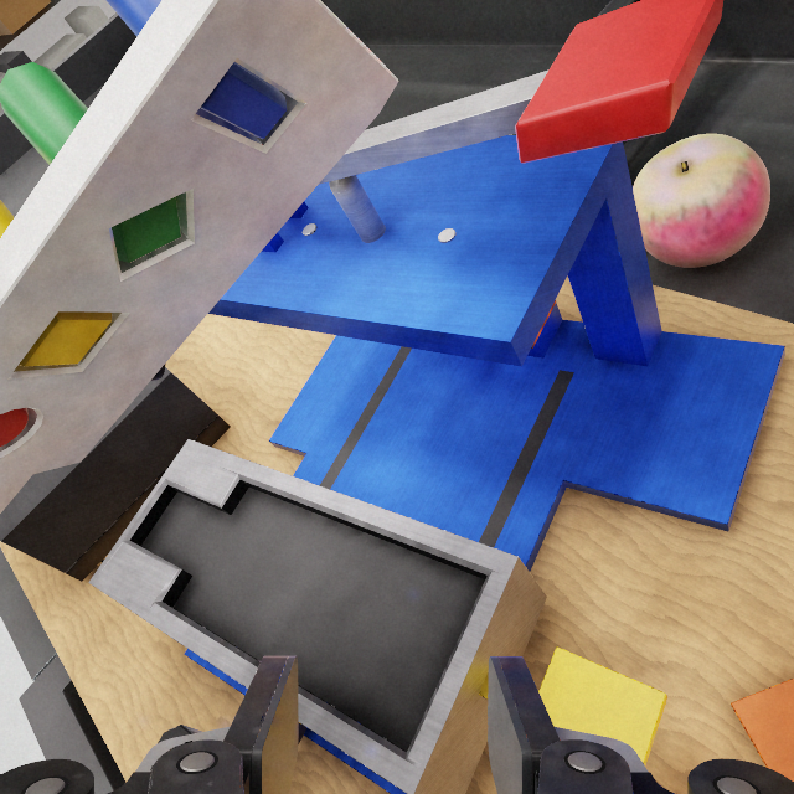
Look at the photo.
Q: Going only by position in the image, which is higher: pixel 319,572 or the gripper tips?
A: Pixel 319,572 is higher in the image.
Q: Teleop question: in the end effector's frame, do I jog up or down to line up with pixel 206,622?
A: In the gripper frame, the vertical direction toward pixel 206,622 is down.
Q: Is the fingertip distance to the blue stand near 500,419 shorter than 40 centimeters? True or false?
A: true
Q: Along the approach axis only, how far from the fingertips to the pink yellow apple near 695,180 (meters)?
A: The pink yellow apple near 695,180: 0.276 meters.
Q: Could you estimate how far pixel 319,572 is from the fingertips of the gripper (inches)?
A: Distance is 6.1 inches.
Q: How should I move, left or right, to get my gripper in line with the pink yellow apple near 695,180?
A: Right.
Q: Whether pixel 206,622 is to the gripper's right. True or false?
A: false
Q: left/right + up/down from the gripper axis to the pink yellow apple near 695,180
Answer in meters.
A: Go 0.182 meters to the right and 0.186 meters up.
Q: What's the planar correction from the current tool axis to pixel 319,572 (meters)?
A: The in-plane displacement from the gripper axis to pixel 319,572 amounts to 0.033 meters to the left and 0.018 meters down.
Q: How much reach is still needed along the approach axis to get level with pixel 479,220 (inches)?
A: That'd be 4.4 inches.
